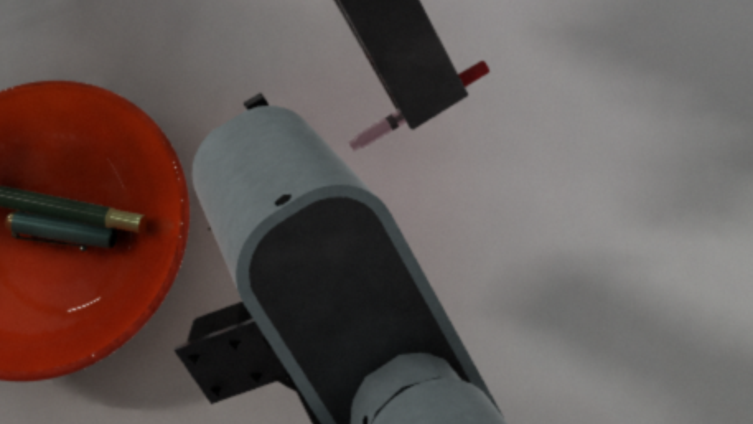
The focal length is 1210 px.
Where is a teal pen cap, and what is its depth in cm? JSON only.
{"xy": [35, 221], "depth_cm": 63.8}
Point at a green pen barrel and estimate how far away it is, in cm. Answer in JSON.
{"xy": [126, 223], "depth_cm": 62.9}
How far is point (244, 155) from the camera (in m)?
0.379
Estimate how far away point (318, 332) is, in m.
0.352
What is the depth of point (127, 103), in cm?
63.4
